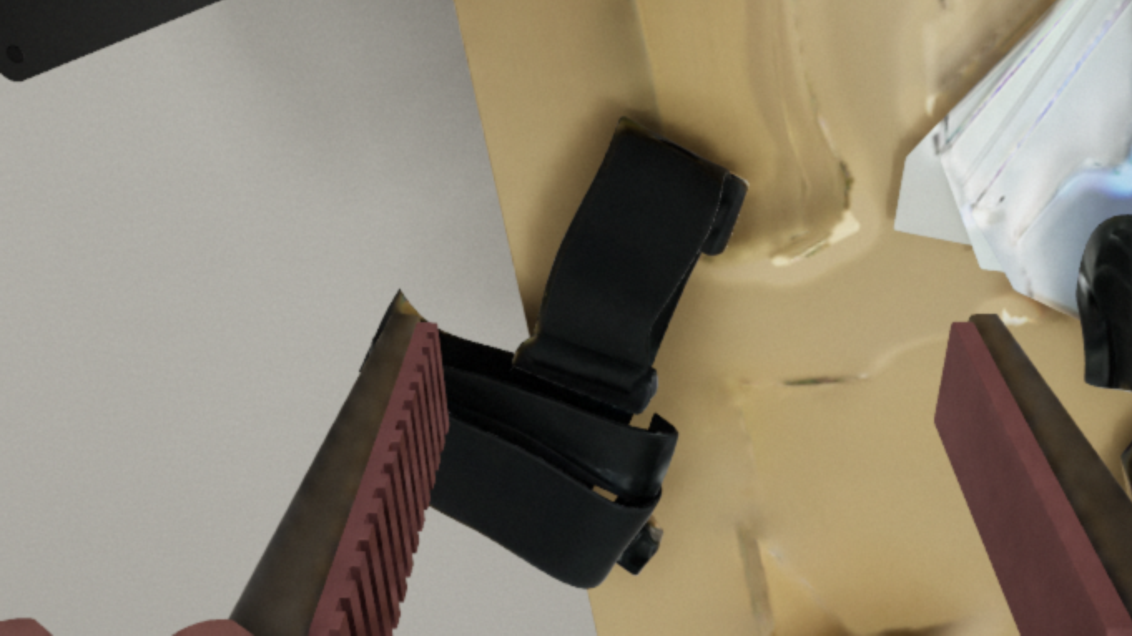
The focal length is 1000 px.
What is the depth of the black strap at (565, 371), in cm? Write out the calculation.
True size ≈ 14.4 cm
Endpoints: (520, 557), (628, 118)
Size in the image = √((628 - 520)² + (557 - 118)²) = 452 px
Depth = focal length × true size / size in the image = 1000 × 14.4 / 452 = 31.9 cm
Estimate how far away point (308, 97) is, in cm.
107.8
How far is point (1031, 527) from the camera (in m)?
0.12
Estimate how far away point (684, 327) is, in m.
0.33
